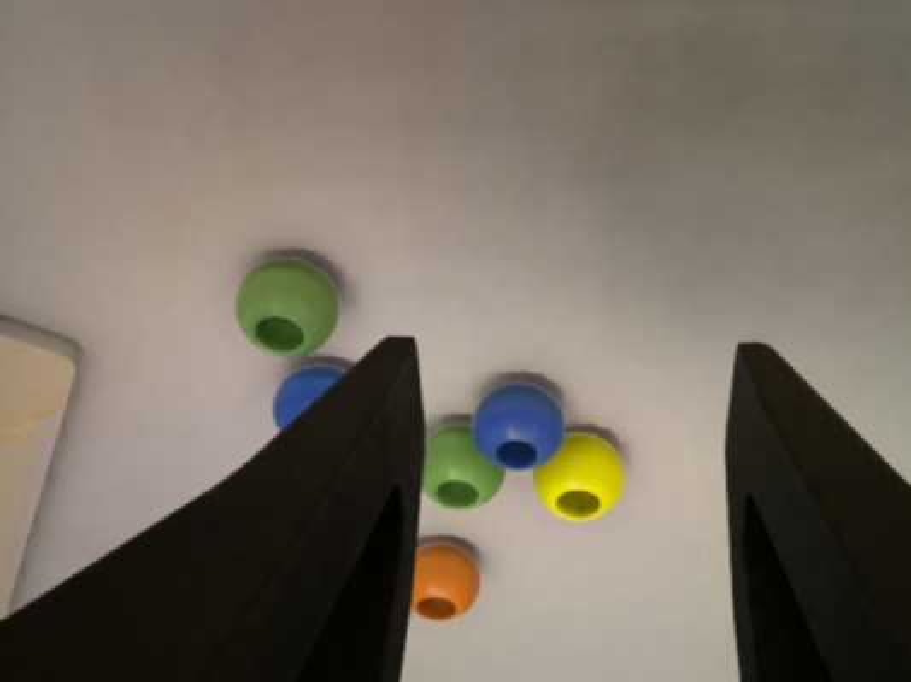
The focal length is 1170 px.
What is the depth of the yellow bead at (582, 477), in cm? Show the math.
Real span ≈ 1.8 cm
Edge pixels: (552, 511), (611, 445)
Span in the image = √((611 − 552)² + (511 − 445)²) = 89 px
Depth = focal length × real span / span in the image = 1170 × 1.8 / 89 = 23.7 cm
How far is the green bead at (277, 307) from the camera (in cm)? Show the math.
Real span ≈ 1.9 cm
Edge pixels: (235, 307), (340, 307)
Span in the image = 340 − 235 = 105 px
Depth = focal length × real span / span in the image = 1170 × 1.9 / 105 = 21.2 cm
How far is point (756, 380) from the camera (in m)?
0.100
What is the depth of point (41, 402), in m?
0.243
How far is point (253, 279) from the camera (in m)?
0.212
